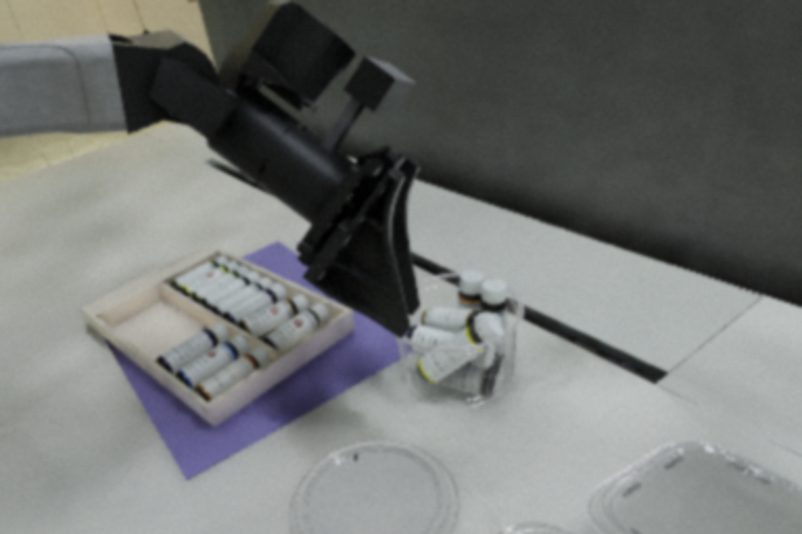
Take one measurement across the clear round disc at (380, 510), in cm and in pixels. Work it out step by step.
Real size ≈ 12.2 cm
Opposite edges: (290, 510), (456, 510)
Apparent size = 456 - 290 = 166 px
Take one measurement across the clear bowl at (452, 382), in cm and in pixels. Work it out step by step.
Real size ≈ 10.2 cm
Opposite edges: (409, 385), (515, 334)
Apparent size = √((515 - 409)² + (385 - 334)²) = 118 px
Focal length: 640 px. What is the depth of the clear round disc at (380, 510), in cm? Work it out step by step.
Distance = focal length · real size / apparent size = 640 · 12.2 / 166 = 47.0 cm
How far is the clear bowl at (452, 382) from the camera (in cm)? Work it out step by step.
Distance = focal length · real size / apparent size = 640 · 10.2 / 118 = 55.3 cm
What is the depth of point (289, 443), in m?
0.546
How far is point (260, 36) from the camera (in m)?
0.439
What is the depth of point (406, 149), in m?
1.021
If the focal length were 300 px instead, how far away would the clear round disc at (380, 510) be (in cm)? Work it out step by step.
Distance = focal length · real size / apparent size = 300 · 12.2 / 166 = 22.0 cm
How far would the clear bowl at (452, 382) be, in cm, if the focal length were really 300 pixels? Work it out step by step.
Distance = focal length · real size / apparent size = 300 · 10.2 / 118 = 25.9 cm
